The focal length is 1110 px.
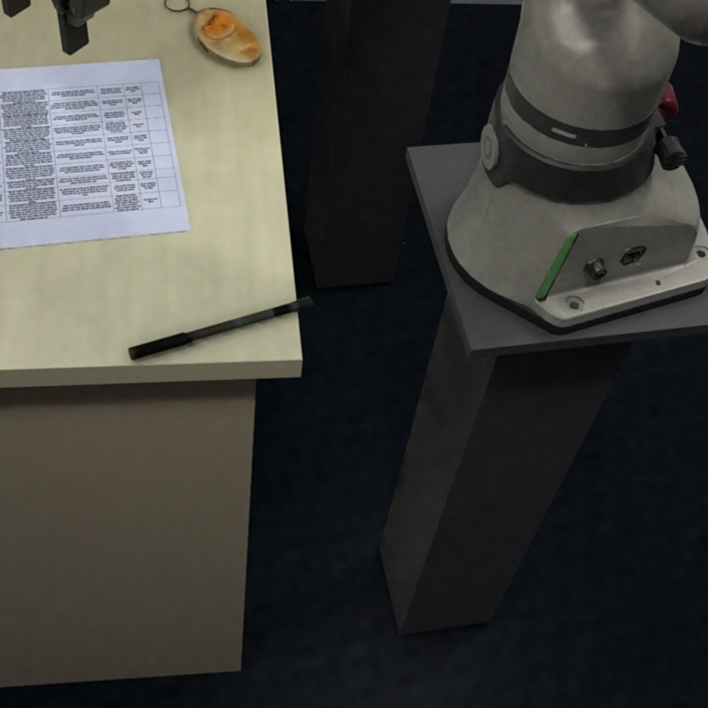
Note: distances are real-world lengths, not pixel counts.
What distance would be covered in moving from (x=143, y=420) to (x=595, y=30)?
48.6 centimetres

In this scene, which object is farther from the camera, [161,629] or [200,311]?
[161,629]

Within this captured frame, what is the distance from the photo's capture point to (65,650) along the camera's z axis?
4.436 ft

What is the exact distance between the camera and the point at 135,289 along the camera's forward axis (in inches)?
34.90

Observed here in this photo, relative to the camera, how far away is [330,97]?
5.186 ft

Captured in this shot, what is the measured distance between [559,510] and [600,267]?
857 millimetres

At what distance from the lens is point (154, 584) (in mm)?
1224

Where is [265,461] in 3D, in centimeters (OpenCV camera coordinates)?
(-13.1, 16.0, 166.0)

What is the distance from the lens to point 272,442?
5.513ft

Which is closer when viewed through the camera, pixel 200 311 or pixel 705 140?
pixel 200 311

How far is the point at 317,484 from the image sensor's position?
164.6 centimetres

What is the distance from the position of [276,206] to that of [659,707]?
943 millimetres

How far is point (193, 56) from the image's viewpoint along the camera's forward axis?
105.6 cm

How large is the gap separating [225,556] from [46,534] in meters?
0.19

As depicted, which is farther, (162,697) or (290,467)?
(290,467)

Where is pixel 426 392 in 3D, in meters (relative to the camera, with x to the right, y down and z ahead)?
(0.080, 0.043, 1.237)

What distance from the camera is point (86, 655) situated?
4.502ft
